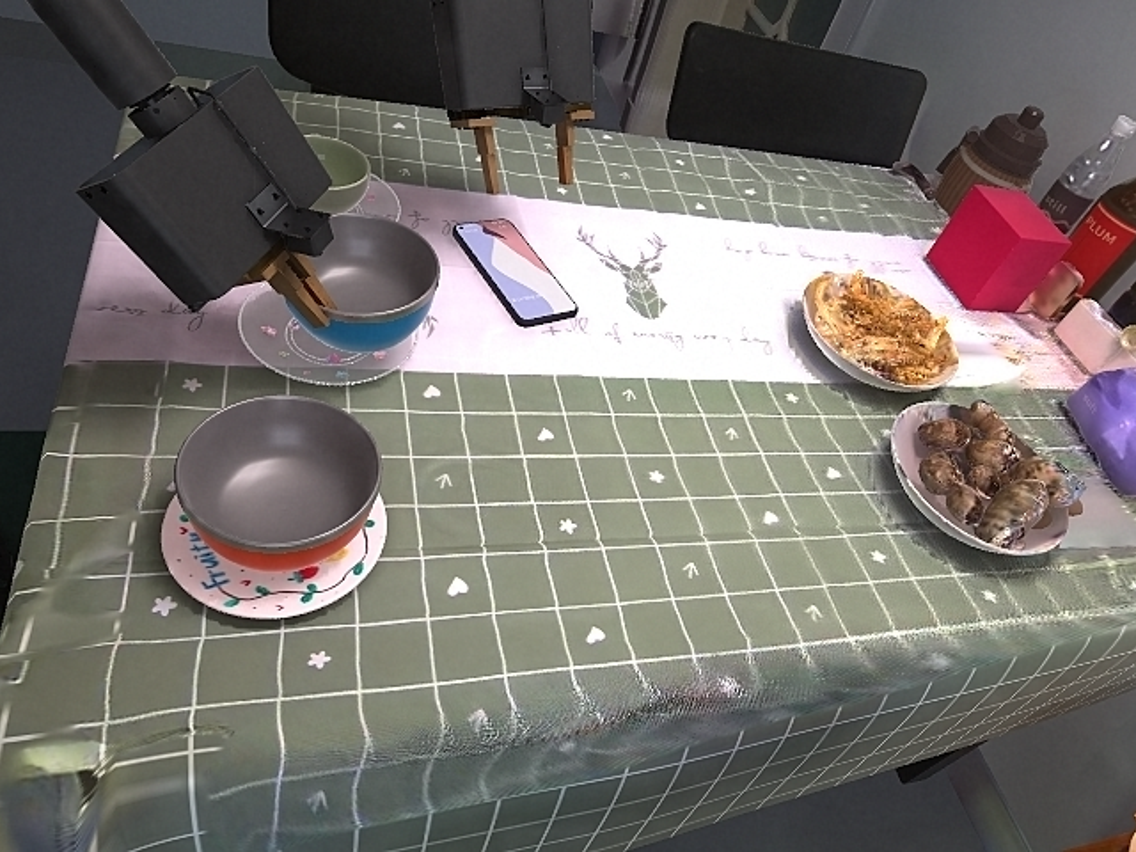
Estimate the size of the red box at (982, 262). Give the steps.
Physical size ≈ 15.1 cm
Edges: (955, 296), (1033, 202)
Size in the image = √((1033 − 955)² + (296 − 202)²) = 122 px
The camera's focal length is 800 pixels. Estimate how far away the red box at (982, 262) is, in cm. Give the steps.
Depth = focal length × physical size / size in the image = 800 × 15.1 / 122 = 99.0 cm
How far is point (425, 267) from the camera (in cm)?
66.7
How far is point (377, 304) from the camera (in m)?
0.67
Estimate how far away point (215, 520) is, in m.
0.52
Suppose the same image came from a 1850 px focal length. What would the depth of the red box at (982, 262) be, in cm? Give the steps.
Depth = focal length × physical size / size in the image = 1850 × 15.1 / 122 = 229.0 cm
